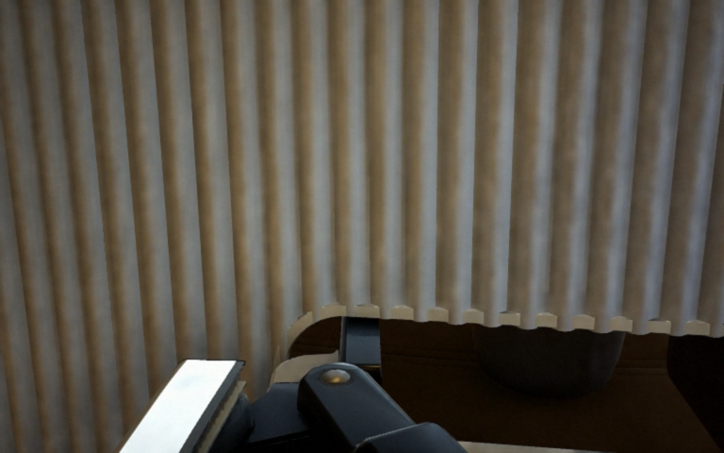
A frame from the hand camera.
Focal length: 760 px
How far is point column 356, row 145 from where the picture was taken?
Looking through the camera, point column 356, row 145 is about 132mm away.
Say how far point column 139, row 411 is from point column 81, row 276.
A straight line from point column 139, row 411 to point column 81, row 276 would be 30mm long.
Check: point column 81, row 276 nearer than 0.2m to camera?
yep
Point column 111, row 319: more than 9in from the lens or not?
nope
